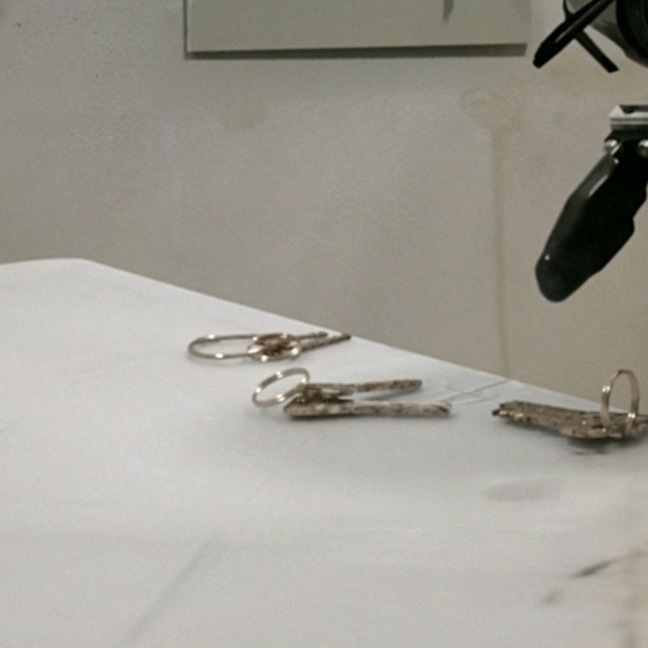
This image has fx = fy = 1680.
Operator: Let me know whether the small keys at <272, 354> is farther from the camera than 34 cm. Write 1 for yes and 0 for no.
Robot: 1
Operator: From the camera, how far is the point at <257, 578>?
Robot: 42.8 cm
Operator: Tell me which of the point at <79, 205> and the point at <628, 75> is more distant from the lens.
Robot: The point at <628, 75>
